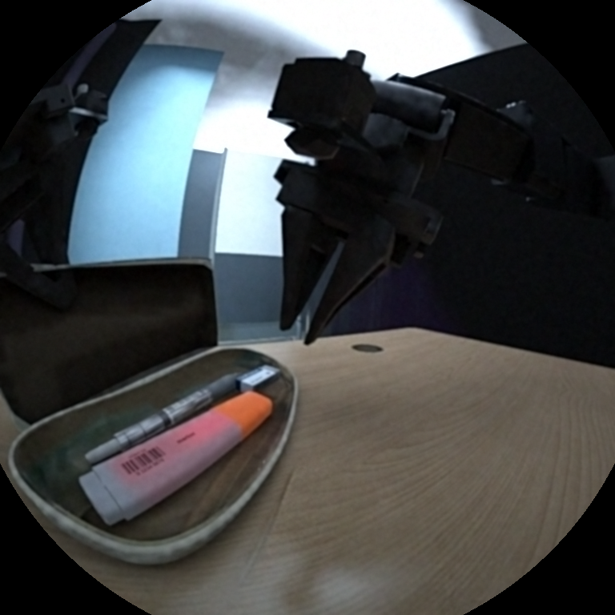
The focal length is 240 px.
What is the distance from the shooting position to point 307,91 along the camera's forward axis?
0.048 meters

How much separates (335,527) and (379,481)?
36 mm

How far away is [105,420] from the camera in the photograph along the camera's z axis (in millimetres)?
87

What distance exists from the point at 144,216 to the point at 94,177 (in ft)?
1.675

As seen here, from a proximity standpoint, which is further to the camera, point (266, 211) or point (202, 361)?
point (266, 211)

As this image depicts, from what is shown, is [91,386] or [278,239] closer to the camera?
[91,386]

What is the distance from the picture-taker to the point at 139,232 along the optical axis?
116.8cm

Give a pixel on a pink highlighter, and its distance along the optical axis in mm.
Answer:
(143, 466), 62 mm

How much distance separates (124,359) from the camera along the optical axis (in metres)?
0.133

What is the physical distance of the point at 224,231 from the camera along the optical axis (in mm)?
1664

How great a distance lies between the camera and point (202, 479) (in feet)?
0.262

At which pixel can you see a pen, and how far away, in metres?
(149, 428), 0.095 metres

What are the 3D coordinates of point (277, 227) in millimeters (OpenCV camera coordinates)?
(-243, -652, 1840)

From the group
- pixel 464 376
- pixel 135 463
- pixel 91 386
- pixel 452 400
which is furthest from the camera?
pixel 464 376

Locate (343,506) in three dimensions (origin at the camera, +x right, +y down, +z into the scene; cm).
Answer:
(1.6, 8.7, 7.8)

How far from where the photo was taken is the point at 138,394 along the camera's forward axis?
11.8 centimetres

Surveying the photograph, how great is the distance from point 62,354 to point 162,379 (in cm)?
7.6

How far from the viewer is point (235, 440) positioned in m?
0.106

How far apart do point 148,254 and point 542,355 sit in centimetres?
174.6
